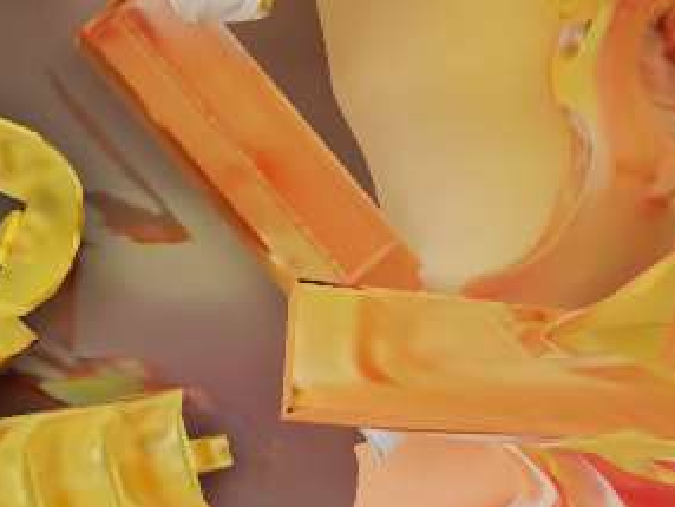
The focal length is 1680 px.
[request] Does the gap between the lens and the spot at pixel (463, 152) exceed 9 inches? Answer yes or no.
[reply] Yes
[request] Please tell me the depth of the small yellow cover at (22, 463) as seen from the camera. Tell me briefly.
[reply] The small yellow cover at (22, 463) sits about 15.7 inches away.
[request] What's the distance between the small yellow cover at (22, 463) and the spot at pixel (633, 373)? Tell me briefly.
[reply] About 5.8 inches.
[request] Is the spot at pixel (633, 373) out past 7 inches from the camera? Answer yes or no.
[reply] Yes
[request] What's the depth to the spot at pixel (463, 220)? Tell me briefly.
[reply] Its depth is about 16.8 inches.
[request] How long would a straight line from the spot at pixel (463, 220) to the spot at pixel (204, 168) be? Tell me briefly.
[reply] It's about 2.7 inches.
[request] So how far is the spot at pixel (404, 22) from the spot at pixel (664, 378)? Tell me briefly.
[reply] The distance is about 4.6 inches.
